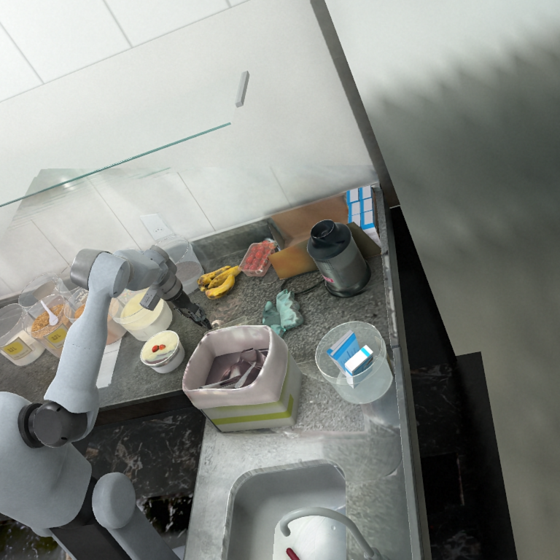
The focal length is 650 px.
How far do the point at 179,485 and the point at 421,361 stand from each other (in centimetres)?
118.6

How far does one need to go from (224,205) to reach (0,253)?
904 mm

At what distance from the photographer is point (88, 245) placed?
7.890 feet

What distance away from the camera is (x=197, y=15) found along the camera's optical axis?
1.77 metres

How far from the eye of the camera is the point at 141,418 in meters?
3.21

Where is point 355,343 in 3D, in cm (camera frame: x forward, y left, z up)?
(170.7, -19.7, -16.6)

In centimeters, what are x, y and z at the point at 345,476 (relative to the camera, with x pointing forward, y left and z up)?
(157.4, -15.9, -47.3)

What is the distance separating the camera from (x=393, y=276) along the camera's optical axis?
1864 millimetres

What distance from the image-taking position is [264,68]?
186.9 centimetres

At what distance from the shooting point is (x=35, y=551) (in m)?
2.94

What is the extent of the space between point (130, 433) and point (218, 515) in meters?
1.68

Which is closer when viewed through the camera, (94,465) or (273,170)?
(273,170)

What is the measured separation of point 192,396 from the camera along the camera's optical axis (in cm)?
167.6

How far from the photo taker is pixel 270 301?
2050 mm

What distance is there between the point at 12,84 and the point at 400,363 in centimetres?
139.2

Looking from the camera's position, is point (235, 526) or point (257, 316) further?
point (257, 316)

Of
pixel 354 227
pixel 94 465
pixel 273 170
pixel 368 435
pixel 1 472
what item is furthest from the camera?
pixel 94 465
